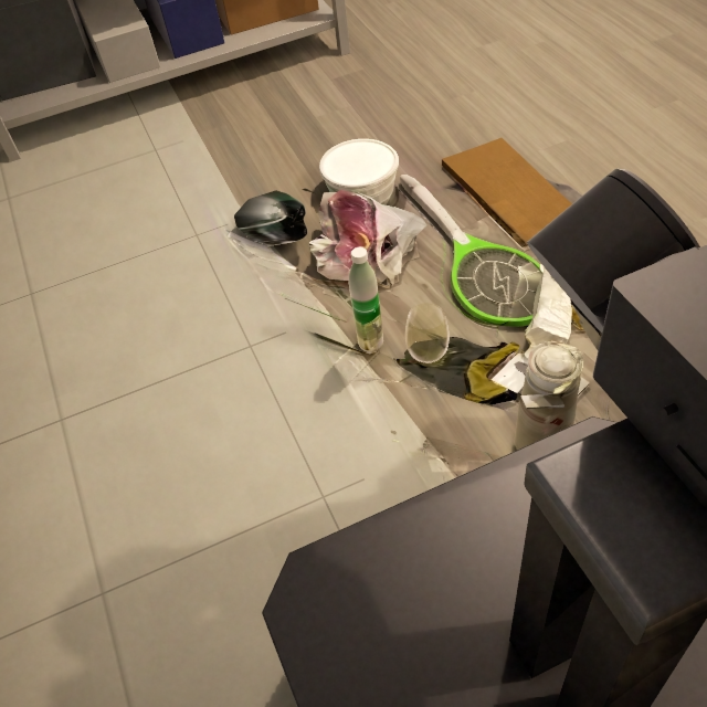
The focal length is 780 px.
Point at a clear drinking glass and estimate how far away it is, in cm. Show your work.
Pixel: (432, 320)
Edge pixels: (427, 302), (427, 363)
Size in pixels = 363 − 302 = 61 px
Real size ≈ 11.9 cm
Distance = focal length × real size ÷ size in pixels = 780 × 11.9 ÷ 61 = 152.2 cm
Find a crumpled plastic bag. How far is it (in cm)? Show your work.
Pixel: (380, 233)
Edge pixels: (321, 229), (404, 254)
Size in pixels = √((404 − 321)² + (254 − 229)²) = 87 px
Real size ≈ 19.1 cm
Distance = focal length × real size ÷ size in pixels = 780 × 19.1 ÷ 87 = 171.2 cm
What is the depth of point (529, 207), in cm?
179.4
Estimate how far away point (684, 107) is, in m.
2.026
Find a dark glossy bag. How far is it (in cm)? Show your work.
Pixel: (274, 213)
Edge pixels: (264, 194), (277, 245)
Size in pixels = √((277 − 264)² + (245 − 194)²) = 53 px
Real size ≈ 12.6 cm
Distance = focal length × real size ÷ size in pixels = 780 × 12.6 ÷ 53 = 185.4 cm
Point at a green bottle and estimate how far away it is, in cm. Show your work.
Pixel: (370, 298)
Edge pixels: (351, 301), (378, 297)
Size in pixels = √((378 − 351)² + (301 − 297)²) = 27 px
Real size ≈ 5.3 cm
Distance = focal length × real size ÷ size in pixels = 780 × 5.3 ÷ 27 = 153.1 cm
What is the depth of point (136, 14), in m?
2.149
